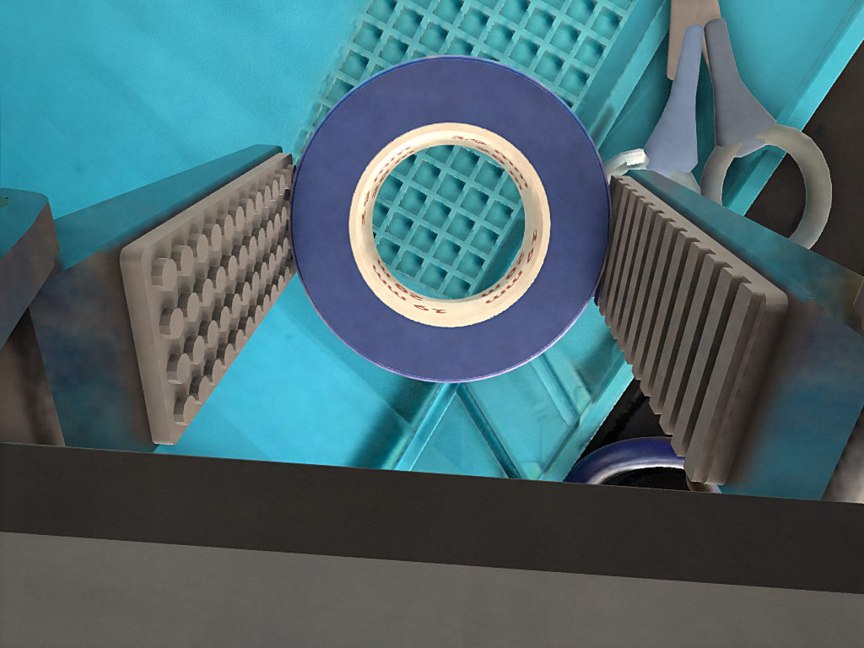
The blue tape roll measures 5.3 centimetres across.
Of the two, the small scissors at [692, 18] and the blue tape roll, the one nearest the camera is the blue tape roll.
